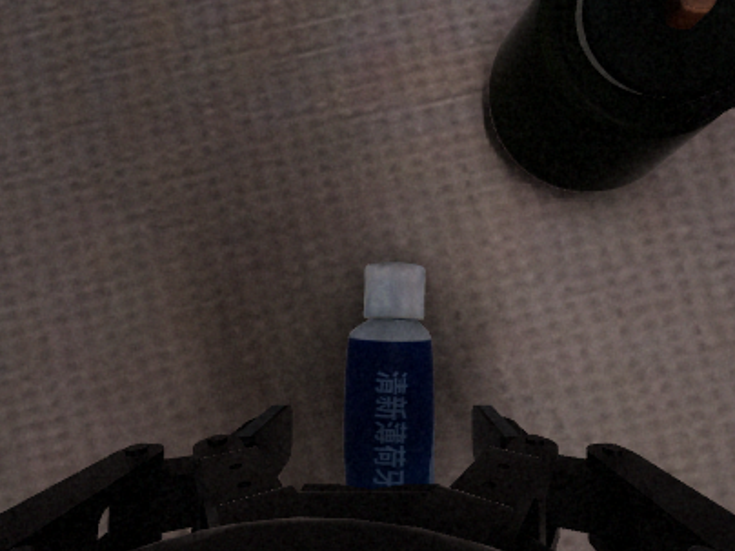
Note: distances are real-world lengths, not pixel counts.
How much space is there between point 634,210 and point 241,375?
22.0 centimetres

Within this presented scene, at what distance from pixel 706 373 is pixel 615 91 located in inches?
5.81

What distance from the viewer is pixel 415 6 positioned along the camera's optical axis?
0.190m

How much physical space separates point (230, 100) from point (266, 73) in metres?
0.024

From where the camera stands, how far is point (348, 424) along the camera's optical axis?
0.150 m

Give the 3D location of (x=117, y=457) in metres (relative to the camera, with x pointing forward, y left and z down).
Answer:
(0.093, 0.063, 0.047)

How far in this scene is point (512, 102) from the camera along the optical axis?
15.2 centimetres

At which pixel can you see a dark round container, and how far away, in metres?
[594,126], 0.126 metres

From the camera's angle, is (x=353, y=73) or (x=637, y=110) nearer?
(x=637, y=110)

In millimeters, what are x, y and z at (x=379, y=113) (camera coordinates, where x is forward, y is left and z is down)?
(187, -9, -84)

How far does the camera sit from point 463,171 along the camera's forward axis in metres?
0.180

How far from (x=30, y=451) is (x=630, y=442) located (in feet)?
0.998

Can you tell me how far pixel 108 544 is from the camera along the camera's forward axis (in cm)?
8.7

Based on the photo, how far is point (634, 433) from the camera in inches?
6.30

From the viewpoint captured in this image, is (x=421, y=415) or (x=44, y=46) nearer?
(x=421, y=415)

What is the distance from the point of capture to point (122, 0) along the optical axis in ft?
0.673

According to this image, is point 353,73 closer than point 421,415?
No

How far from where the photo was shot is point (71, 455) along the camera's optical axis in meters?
0.185
